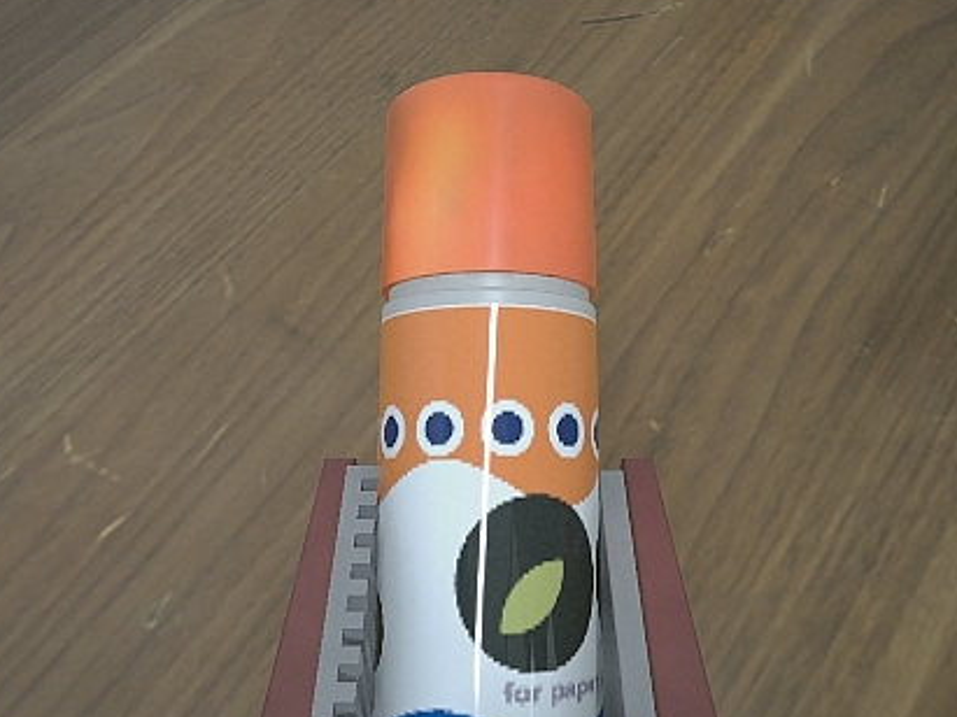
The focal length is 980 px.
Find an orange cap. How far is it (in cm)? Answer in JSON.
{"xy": [466, 178], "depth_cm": 11.3}
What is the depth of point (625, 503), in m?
0.114
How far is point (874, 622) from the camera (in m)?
0.221
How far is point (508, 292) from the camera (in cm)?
11.1
